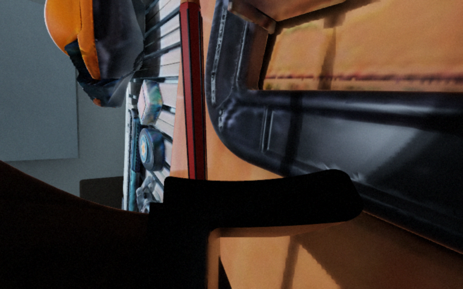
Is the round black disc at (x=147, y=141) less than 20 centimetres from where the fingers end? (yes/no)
No.
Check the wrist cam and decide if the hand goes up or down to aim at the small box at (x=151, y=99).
Up.
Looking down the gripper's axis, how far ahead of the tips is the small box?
23.0 centimetres.
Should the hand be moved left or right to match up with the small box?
Left.
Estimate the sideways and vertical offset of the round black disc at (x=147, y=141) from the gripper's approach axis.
Left 12.7 centimetres, down 2.3 centimetres.
